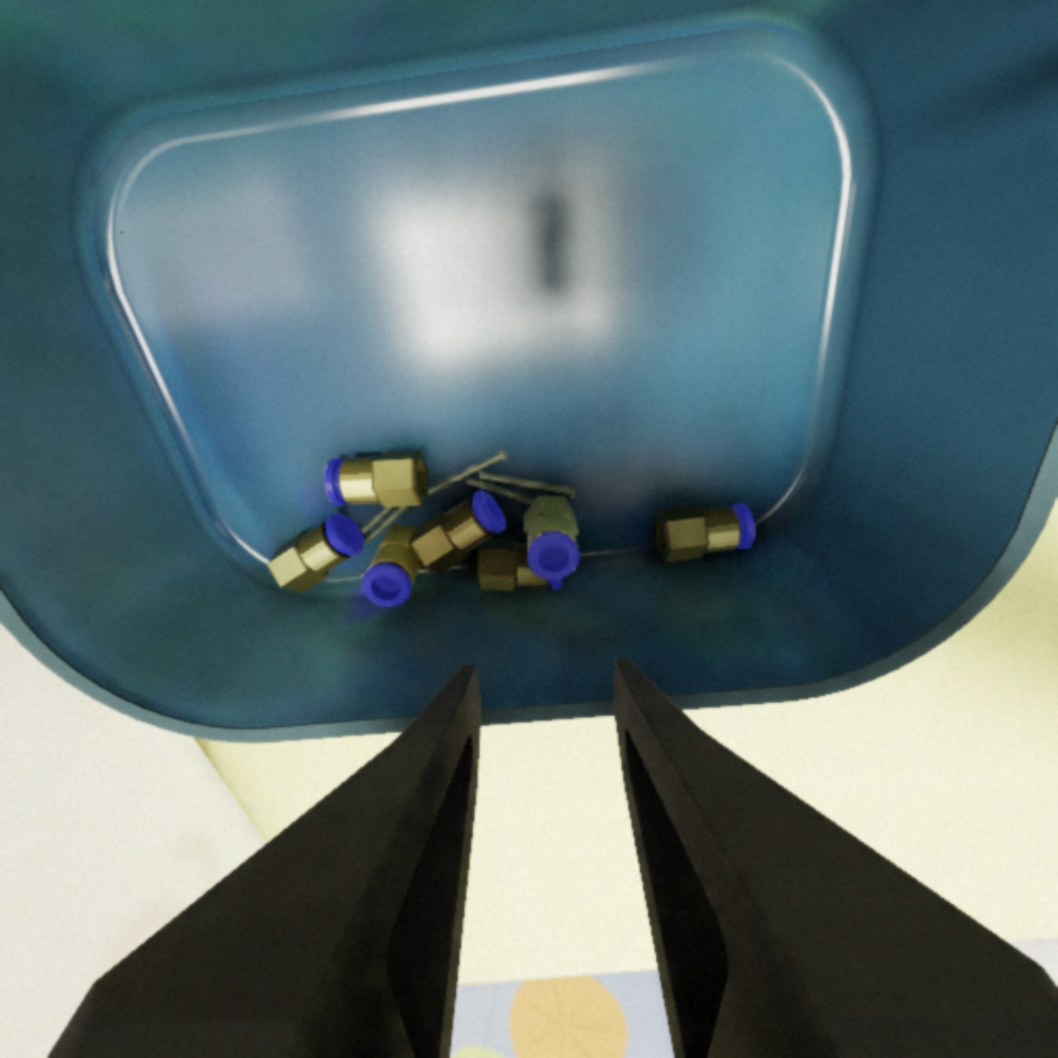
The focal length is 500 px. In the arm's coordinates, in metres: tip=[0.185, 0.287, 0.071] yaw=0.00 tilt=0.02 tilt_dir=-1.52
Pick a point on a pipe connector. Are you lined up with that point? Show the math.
Pipe connector: pixel (543, 519)
Spot straight below the gripper: (540, 530)
Gap right in the image: about 0.001 m
Gap up in the image: about 0.015 m
Image right, in the arm's axes = (cos(yaw), sin(yaw)) = (cos(0.00), sin(0.00)) = (1.000, 0.000)
Image up, in the arm's axes = (-sin(yaw), cos(yaw)) = (0.000, 1.000)
Move = gap right * image right + gap up * image up = 0.001 * (1.000, 0.000) + 0.015 * (0.000, 1.000) = (0.001, 0.015) m
Target = tip + move = (0.185, 0.287) + (0.001, 0.015) = (0.186, 0.302) m
Length of the move = sqrt(0.001^2 + 0.015^2) = 0.015 m
Lined up (within 0.02 m)? 0.015 < 0.02, so yes
